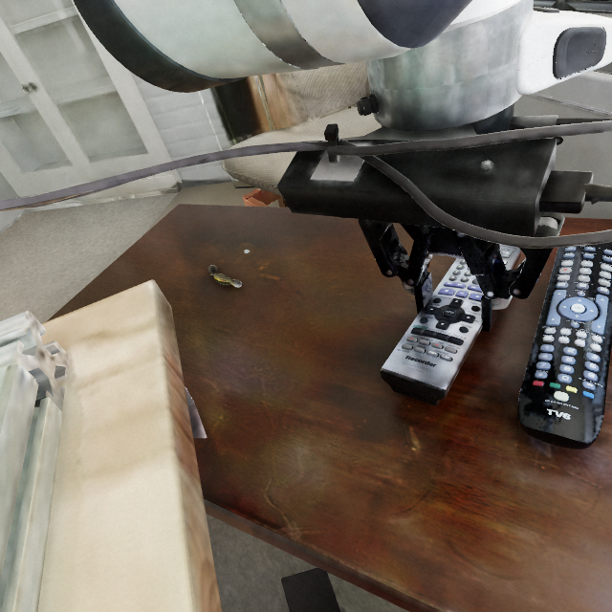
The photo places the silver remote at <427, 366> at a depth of 32 cm.
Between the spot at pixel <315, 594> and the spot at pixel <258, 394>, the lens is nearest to the spot at pixel <258, 394>.
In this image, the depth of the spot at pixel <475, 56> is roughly 21 cm.
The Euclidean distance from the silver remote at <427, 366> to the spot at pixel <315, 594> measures 53 cm.
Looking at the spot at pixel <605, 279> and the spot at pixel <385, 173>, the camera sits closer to the spot at pixel <385, 173>.
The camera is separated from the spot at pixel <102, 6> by 18 cm.
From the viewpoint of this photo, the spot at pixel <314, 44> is 16 cm away.
